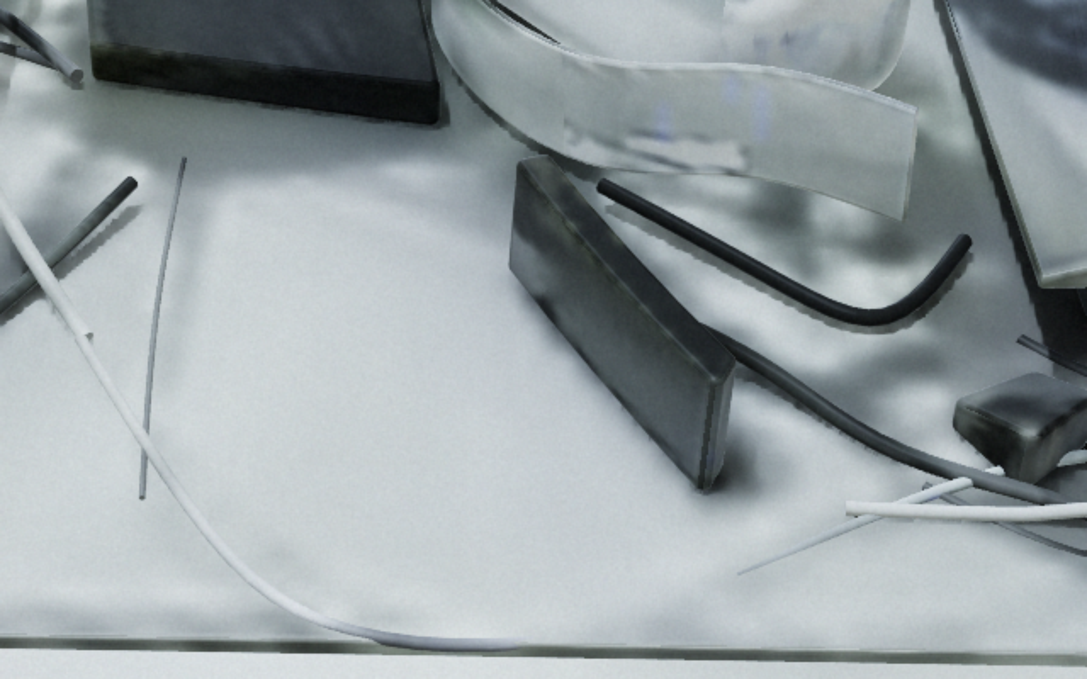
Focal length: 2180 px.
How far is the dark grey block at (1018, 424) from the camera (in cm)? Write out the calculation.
Real size ≈ 3.5 cm
Edge pixels: (980, 453), (1071, 385)
Size in the image = √((1071 − 980)² + (453 − 385)²) = 114 px
Depth = focal length × real size ÷ size in the image = 2180 × 3.5 ÷ 114 = 66.9 cm
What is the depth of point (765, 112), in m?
0.739
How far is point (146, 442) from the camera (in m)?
0.663
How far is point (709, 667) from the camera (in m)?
0.602
